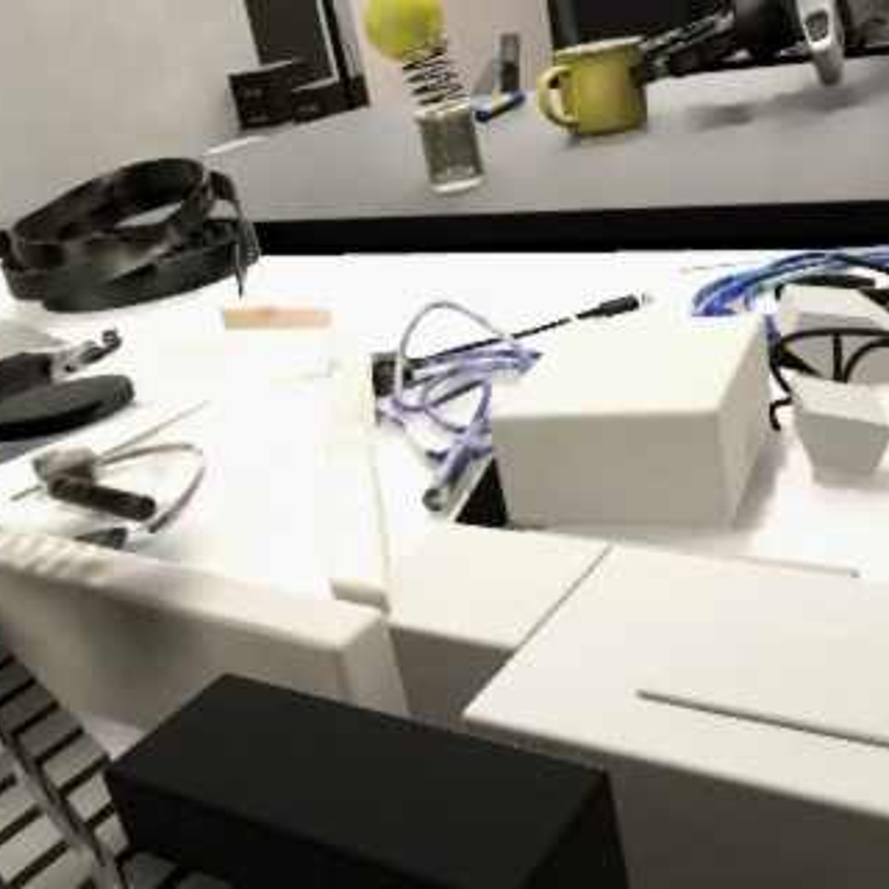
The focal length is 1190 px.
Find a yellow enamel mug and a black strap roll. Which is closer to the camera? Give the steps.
Yellow enamel mug: at (612, 98), depth ≈ 120.6 cm
Black strap roll: at (79, 265), depth ≈ 95.6 cm
Comparison: 95.6 < 120.6
Answer: black strap roll
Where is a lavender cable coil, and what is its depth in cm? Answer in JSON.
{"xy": [457, 465], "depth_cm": 53.9}
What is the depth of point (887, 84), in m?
1.229
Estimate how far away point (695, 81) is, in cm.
149.8
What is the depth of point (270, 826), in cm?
26.4
